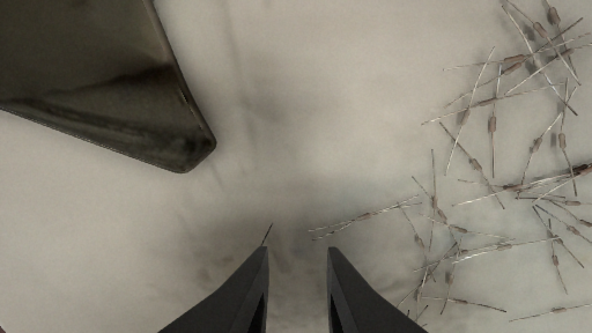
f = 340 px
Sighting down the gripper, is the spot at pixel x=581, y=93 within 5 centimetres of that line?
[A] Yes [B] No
[B]
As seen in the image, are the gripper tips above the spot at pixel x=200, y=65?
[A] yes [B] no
[B]
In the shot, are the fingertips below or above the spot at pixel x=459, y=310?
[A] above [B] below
[A]
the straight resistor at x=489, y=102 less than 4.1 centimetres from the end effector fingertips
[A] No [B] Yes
[A]
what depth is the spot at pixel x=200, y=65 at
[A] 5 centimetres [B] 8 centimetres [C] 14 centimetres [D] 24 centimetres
[C]
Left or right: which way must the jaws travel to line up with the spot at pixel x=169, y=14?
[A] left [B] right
[A]
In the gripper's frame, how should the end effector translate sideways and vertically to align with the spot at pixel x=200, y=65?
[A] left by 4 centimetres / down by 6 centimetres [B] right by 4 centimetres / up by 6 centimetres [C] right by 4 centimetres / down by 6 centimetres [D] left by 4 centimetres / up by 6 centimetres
[D]
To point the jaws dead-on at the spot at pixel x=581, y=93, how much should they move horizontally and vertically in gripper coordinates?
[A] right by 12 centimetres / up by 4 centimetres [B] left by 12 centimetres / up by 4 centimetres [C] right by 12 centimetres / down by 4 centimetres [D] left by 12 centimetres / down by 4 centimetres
[A]
